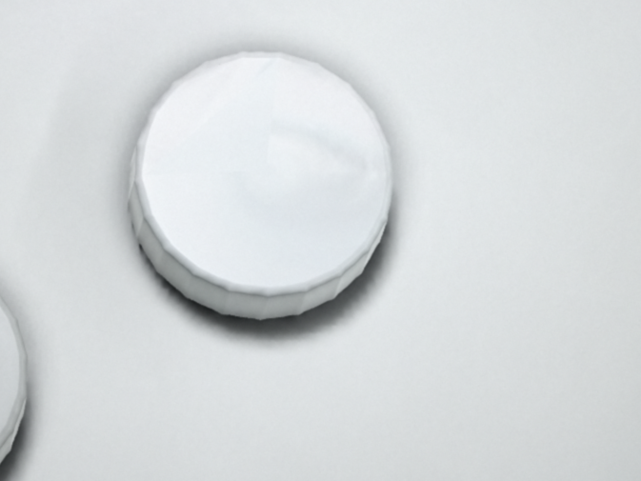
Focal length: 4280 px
- From the viewpoint of this shot, is point (220,236) under 30 cm away?
- no
- What's the camera's distance to the white cap near (291,167), in cm?
- 64.6 cm
- What depth does the camera see point (169,109) at, in cm?
- 64.7 cm
- If I'm looking through this camera, how far away is point (19,348), in cm?
- 63.2 cm
- I'd like the distance from the camera to point (280,121). Measure in cm.
- 64.8 cm
- So how far away from us is point (147,241) in this picture, in cm?
- 64.7 cm
